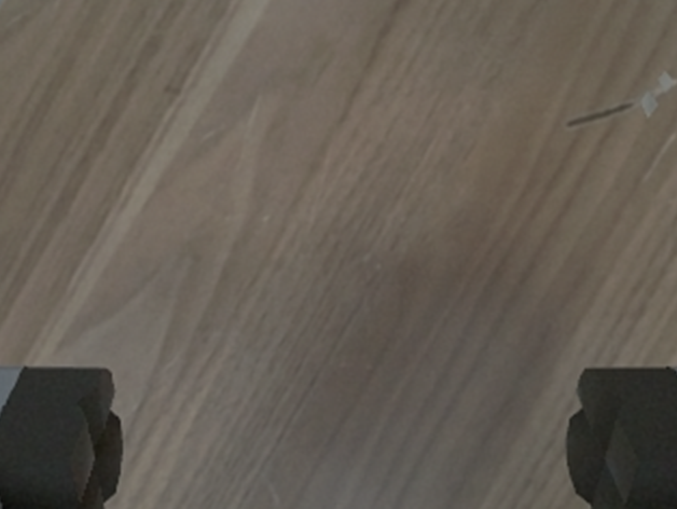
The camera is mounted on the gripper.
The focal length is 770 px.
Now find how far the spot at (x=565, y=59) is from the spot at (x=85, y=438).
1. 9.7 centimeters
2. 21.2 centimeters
2
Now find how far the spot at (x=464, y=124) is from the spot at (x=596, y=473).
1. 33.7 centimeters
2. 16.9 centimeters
2
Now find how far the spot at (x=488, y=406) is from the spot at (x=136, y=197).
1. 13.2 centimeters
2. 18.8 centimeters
1
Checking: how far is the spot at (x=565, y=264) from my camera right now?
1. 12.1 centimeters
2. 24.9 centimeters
2
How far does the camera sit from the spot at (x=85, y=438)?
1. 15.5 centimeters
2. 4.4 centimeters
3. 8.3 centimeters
3
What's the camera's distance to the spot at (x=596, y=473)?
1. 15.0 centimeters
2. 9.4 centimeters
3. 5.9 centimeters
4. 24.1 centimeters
2
